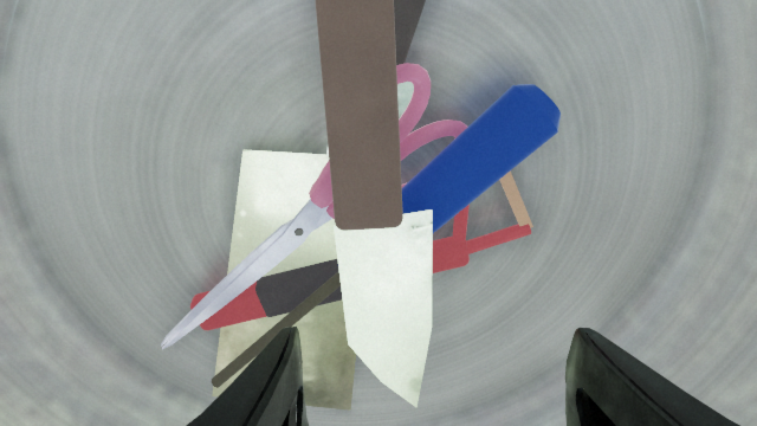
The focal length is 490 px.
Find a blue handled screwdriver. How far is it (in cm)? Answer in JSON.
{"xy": [460, 180], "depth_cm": 21.1}
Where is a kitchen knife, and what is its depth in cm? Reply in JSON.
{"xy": [369, 143], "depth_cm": 18.7}
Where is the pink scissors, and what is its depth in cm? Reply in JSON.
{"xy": [321, 214], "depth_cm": 23.1}
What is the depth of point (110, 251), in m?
0.25
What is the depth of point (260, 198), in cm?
23.6
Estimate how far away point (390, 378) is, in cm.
23.1
